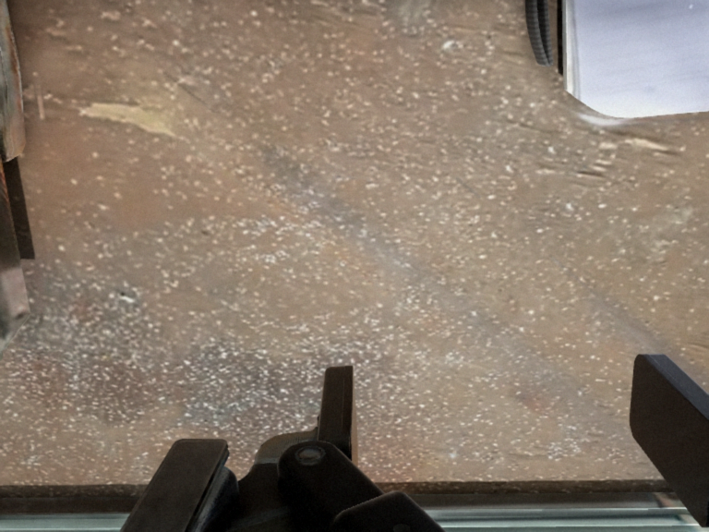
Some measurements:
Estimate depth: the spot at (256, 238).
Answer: 385 mm.
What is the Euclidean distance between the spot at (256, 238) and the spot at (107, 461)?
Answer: 206 mm.
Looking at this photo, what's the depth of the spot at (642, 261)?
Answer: 385 mm.
